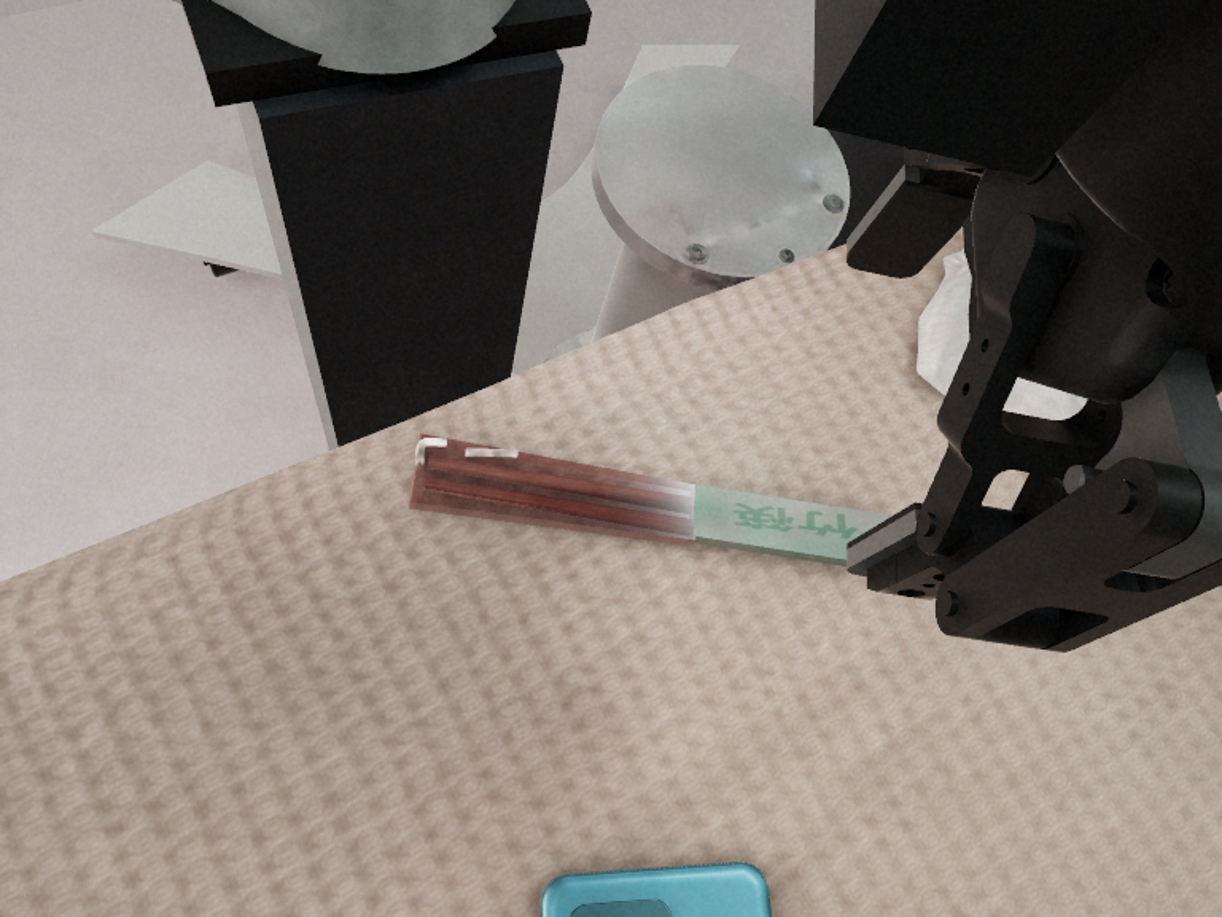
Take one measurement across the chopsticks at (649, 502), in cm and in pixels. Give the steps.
Real size ≈ 2.4 cm
Edge pixels: (643, 539), (654, 477)
Apparent size = √((654 - 643)² + (539 - 477)²) = 63 px
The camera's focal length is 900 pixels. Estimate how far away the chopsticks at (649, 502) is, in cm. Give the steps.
Distance from the camera = focal length · real size / apparent size = 900 · 2.4 / 63 = 34.3 cm
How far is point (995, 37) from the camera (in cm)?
8.1
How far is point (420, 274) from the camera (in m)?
0.531
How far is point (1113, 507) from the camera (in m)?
0.131
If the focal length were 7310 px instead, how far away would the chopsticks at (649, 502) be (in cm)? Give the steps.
Distance from the camera = focal length · real size / apparent size = 7310 · 2.4 / 63 = 278.5 cm
